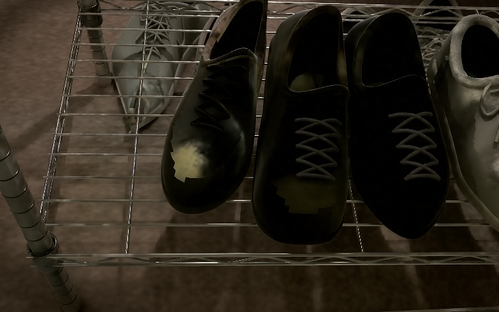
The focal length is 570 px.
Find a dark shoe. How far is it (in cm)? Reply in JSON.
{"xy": [206, 108], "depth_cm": 58.8}
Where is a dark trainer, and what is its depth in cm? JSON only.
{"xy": [391, 124], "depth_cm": 58.5}
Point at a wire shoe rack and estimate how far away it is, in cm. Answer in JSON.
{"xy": [15, 190], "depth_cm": 47.7}
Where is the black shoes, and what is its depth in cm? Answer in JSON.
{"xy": [308, 43], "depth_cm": 72.2}
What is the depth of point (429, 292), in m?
0.731
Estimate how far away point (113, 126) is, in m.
0.864
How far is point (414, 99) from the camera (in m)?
0.584
